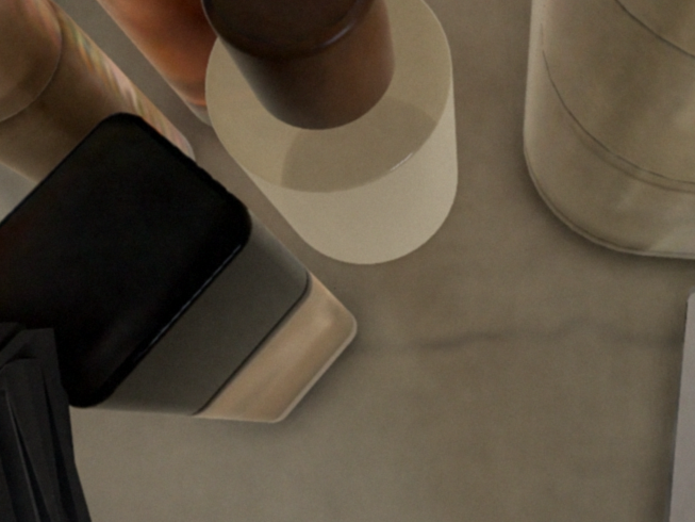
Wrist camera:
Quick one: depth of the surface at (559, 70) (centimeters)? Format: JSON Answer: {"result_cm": 14.8}
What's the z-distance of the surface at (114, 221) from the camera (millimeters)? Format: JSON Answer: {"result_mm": 113}
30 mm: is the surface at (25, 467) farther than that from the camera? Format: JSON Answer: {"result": true}
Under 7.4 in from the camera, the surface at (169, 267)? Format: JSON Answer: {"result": true}
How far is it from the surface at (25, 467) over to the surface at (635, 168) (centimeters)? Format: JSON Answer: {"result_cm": 12.4}
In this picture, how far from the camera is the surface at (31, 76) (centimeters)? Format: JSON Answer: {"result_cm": 15.1}
